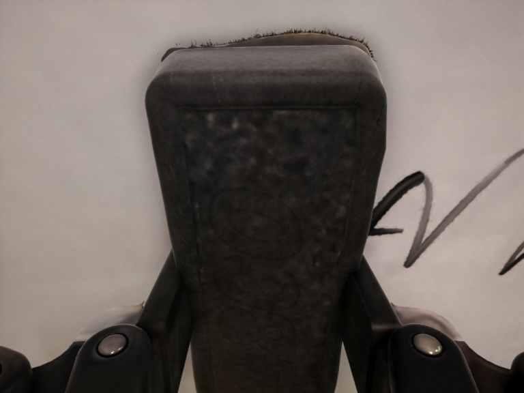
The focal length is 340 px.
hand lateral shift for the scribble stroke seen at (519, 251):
4 in to the right
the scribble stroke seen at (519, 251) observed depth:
5 in
